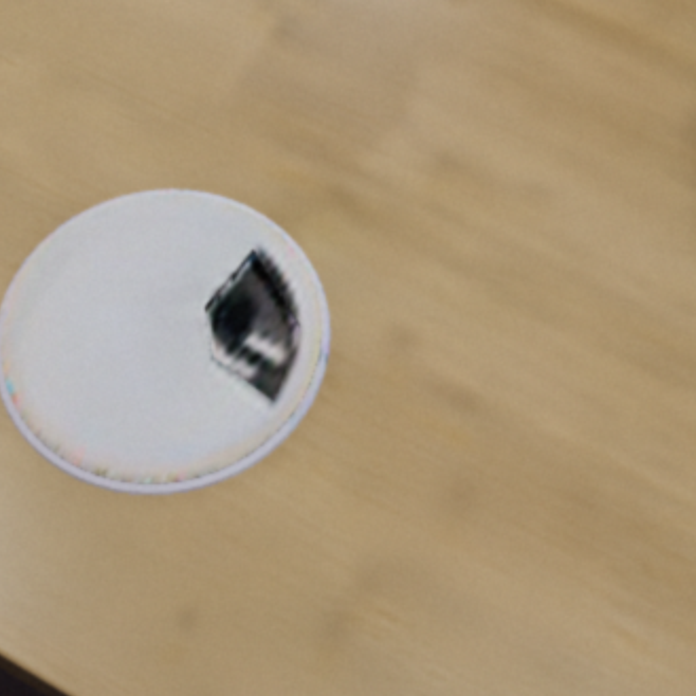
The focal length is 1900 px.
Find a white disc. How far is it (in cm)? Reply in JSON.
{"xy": [115, 383], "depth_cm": 52.4}
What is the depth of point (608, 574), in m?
0.50
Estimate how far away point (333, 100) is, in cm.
57.1
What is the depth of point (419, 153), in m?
0.56
